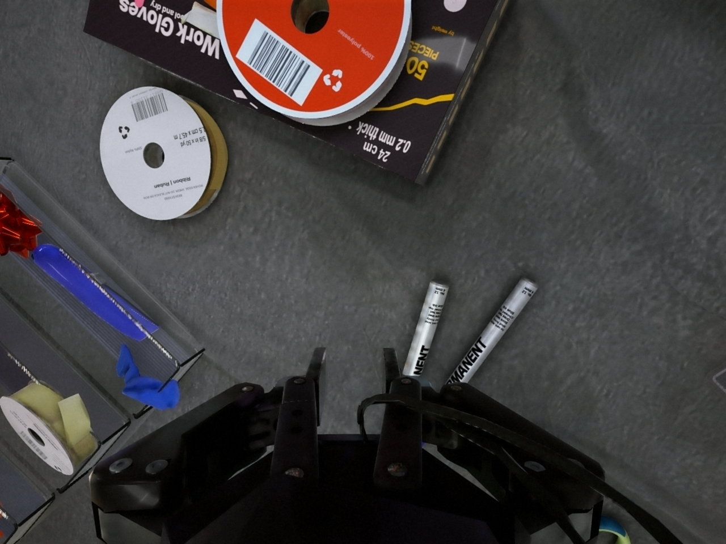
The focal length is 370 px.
| the ribbon spool at column 183, row 134 gripper-relative location (inches) | left by 5.2, then up by 5.4, then forward by 4.4 |
| closest to claw, the roll at column 39, row 428 or the silver marker at column 434, row 306 | silver marker |
| jaw tips to point column 10, row 73 forward along the approach axis (inches) | 6.5 |
